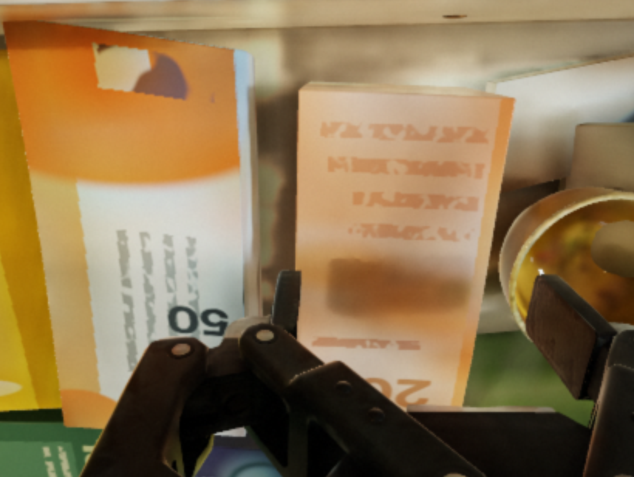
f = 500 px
From the hand's current position, the spot at pixel (546, 129) is to the right.
Compared with the fingertips, the spot at pixel (591, 20) sits off to the side by 8.3 cm to the right.
The gripper's remaining advance to be level with the spot at pixel (591, 20) is 7.5 cm.
Depth-wise, along the approach, the spot at pixel (546, 129) lies in front of the fingers by 6.3 cm.
